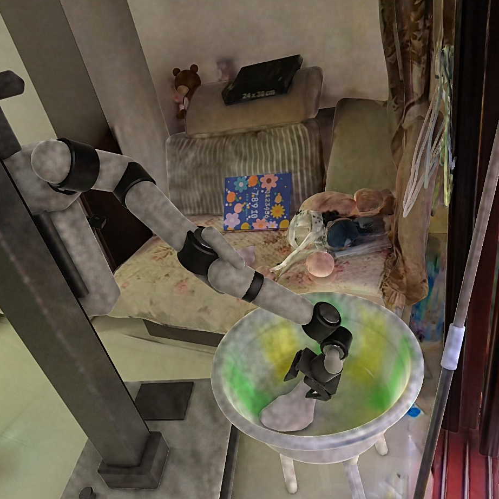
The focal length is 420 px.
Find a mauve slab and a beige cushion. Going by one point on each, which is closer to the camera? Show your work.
Mauve slab: pixel (283, 415), depth ≈ 106.1 cm
Beige cushion: pixel (199, 111), depth ≈ 196.9 cm
Compare the depths: 106.1 < 196.9
Answer: mauve slab
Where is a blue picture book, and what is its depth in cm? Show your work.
Location: (261, 212)
Edges: (224, 203), (290, 200)
Apparent size = √((290 − 224)² + (203 − 200)²) = 66 px
Actual size ≈ 29.3 cm
Depth = focal length × actual size ÷ apparent size = 420 × 29.3 ÷ 66 = 186.5 cm
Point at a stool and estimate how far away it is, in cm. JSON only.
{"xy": [350, 465], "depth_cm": 100.3}
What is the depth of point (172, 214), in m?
0.86
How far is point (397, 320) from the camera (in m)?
1.01
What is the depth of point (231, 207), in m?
1.84
